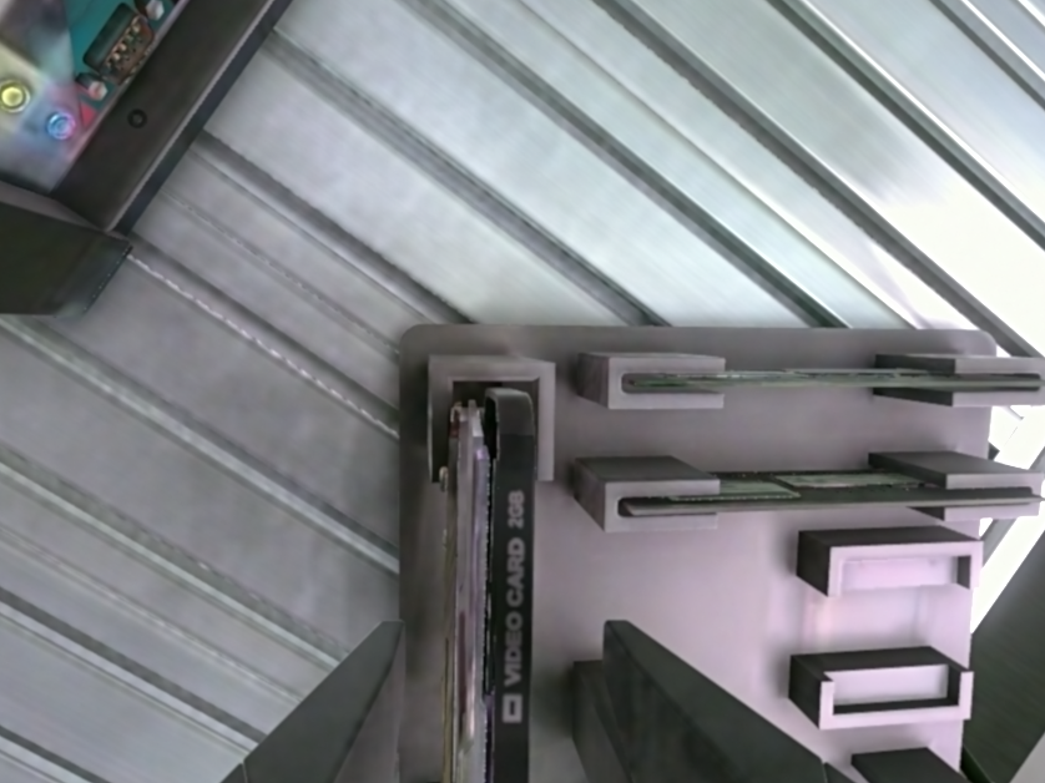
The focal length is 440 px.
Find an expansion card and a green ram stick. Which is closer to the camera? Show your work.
Expansion card: at (494, 757), depth ≈ 7.3 cm
Green ram stick: at (772, 485), depth ≈ 13.9 cm
Compare the depths: 7.3 < 13.9
Answer: expansion card
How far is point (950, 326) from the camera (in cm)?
16.9
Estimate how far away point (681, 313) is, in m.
0.159
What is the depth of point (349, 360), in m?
0.149
